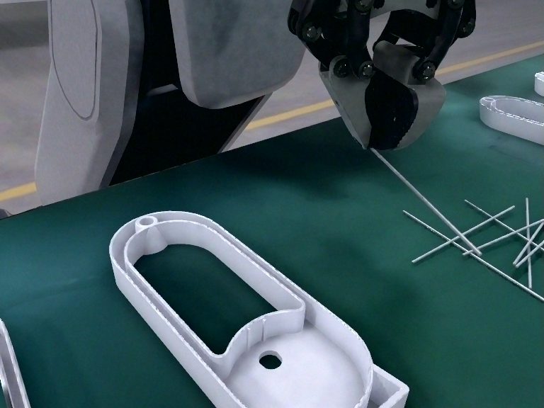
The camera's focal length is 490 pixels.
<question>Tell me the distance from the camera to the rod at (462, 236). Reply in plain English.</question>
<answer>Looks like 193 mm.</answer>
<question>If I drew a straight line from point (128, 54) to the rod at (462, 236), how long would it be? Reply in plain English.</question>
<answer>I get 330 mm.</answer>
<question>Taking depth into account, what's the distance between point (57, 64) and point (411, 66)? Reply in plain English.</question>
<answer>That's roughly 403 mm.</answer>
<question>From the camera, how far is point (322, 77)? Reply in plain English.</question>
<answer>The camera is 244 mm from point (322, 77).</answer>
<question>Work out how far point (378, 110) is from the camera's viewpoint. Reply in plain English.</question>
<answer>255 mm, roughly.</answer>
